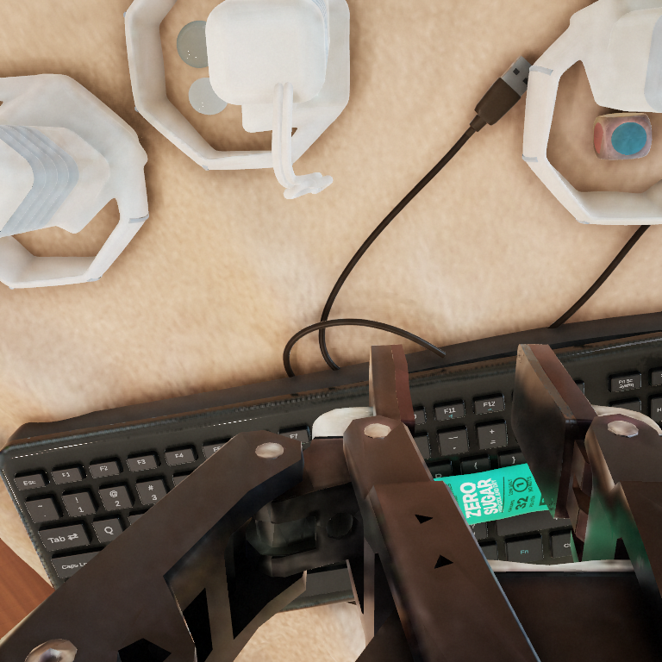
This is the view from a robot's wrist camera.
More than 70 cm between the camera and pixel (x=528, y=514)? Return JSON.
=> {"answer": false}
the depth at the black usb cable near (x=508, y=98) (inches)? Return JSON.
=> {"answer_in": 12.6}
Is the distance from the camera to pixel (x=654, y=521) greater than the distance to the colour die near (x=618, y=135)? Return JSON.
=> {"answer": false}
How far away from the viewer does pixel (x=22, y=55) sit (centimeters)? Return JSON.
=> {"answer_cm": 32.2}
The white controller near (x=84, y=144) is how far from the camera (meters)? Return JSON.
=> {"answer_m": 0.289}
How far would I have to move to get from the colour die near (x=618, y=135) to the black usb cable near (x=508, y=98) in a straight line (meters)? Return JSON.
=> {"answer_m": 0.050}
